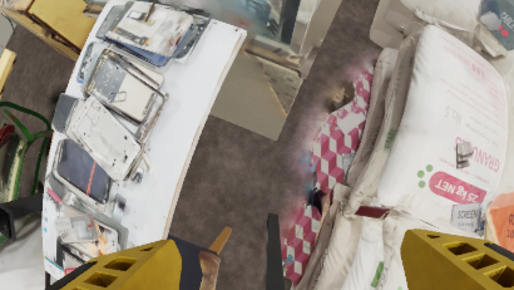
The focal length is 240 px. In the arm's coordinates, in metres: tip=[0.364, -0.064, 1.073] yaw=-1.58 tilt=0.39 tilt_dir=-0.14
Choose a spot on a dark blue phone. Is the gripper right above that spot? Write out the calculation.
Dark blue phone: at (83, 176)
Where the gripper would land: (274, 154)
Error right in the picture ≈ -0.326 m
Error up in the picture ≈ 0.014 m, after correcting for the viewing angle (in raw pixels, the point is below the landing spot)
Picture right, in the arm's axes = (cos(yaw), sin(yaw)) = (cos(-1.58), sin(-1.58)) = (-0.009, -1.000)
Picture up, in the arm's axes = (-sin(yaw), cos(yaw)) = (1.000, -0.009)
Move = error right * picture right + error up * picture up = -0.326 * (-0.009, -1.000) + 0.014 * (1.000, -0.009) = (0.017, 0.326) m
New position = tip + move = (0.364, -0.064) + (0.017, 0.326) = (0.381, 0.262) m
Distance to move = sqrt(0.017^2 + 0.326^2) = 0.326 m
Lined up (within 0.02 m)? 0.326 >= 0.02, so no
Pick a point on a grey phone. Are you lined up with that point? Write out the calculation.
Grey phone: at (183, 52)
Where the gripper would land: (274, 154)
Error right in the picture ≈ -0.133 m
Error up in the picture ≈ 0.187 m
Picture right, in the arm's axes = (cos(yaw), sin(yaw)) = (cos(-1.58), sin(-1.58)) = (-0.009, -1.000)
Picture up, in the arm's axes = (-sin(yaw), cos(yaw)) = (1.000, -0.009)
Move = error right * picture right + error up * picture up = -0.133 * (-0.009, -1.000) + 0.187 * (1.000, -0.009) = (0.188, 0.131) m
New position = tip + move = (0.364, -0.064) + (0.188, 0.131) = (0.552, 0.067) m
Distance to move = sqrt(0.188^2 + 0.131^2) = 0.229 m
Lined up (within 0.02 m)? 0.229 >= 0.02, so no
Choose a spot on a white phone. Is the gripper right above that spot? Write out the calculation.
White phone: at (168, 28)
Where the gripper would land: (274, 154)
Error right in the picture ≈ -0.156 m
Error up in the picture ≈ 0.228 m
Picture right, in the arm's axes = (cos(yaw), sin(yaw)) = (cos(-1.58), sin(-1.58)) = (-0.009, -1.000)
Picture up, in the arm's axes = (-sin(yaw), cos(yaw)) = (1.000, -0.009)
Move = error right * picture right + error up * picture up = -0.156 * (-0.009, -1.000) + 0.228 * (1.000, -0.009) = (0.229, 0.154) m
New position = tip + move = (0.364, -0.064) + (0.229, 0.154) = (0.593, 0.090) m
Distance to move = sqrt(0.229^2 + 0.154^2) = 0.276 m
Lined up (within 0.02 m)? 0.276 >= 0.02, so no
